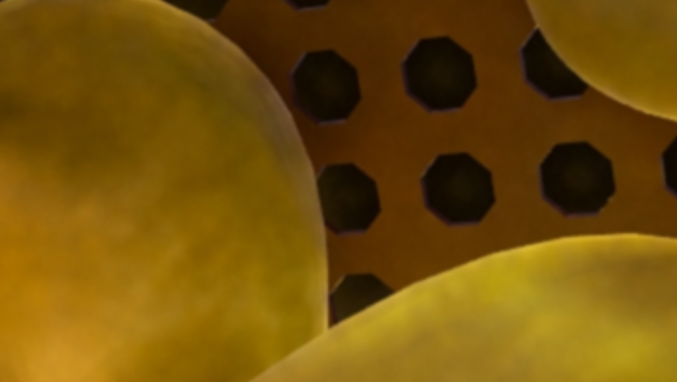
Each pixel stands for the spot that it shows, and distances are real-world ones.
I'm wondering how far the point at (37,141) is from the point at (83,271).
approx. 1.8 centimeters
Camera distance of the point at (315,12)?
approx. 24.3 centimeters
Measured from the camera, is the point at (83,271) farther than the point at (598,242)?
yes
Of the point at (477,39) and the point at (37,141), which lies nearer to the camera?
the point at (37,141)
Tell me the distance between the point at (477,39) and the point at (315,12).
approx. 2.7 centimeters
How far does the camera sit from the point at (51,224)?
approx. 18.4 centimeters
